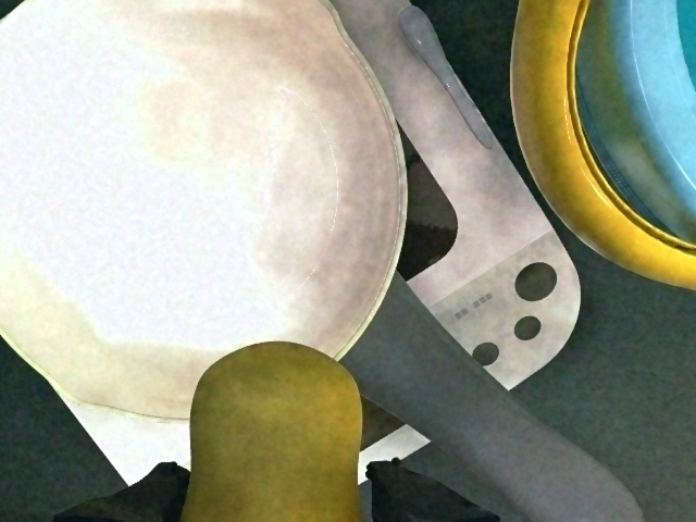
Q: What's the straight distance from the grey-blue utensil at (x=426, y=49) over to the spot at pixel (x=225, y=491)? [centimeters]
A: about 13.1 cm
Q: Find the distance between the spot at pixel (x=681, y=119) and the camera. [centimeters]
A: about 11.0 cm
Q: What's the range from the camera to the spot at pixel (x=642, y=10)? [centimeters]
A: about 10.8 cm
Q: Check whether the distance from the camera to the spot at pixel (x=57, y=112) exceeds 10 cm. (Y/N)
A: Y
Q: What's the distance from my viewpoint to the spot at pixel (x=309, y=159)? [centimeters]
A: about 20.2 cm
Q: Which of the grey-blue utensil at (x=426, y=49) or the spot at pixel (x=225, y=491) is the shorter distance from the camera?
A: the spot at pixel (x=225, y=491)
